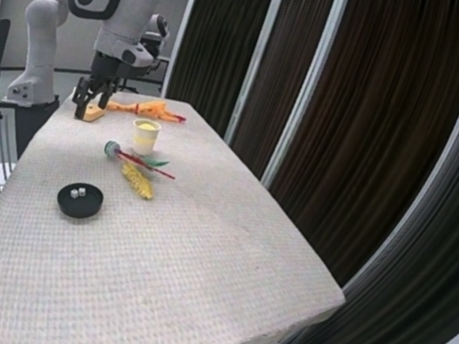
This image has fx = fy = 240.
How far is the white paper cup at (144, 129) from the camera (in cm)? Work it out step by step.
Actual size ~ 6.4 cm
Edge pixels: (134, 129), (160, 129)
Apparent size = 160 - 134 = 26 px
Distance from the camera = focal length * actual size / apparent size = 240 * 6.4 / 26 = 59.1 cm
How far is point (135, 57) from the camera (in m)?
0.392
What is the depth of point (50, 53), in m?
0.614
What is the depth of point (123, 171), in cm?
50.1
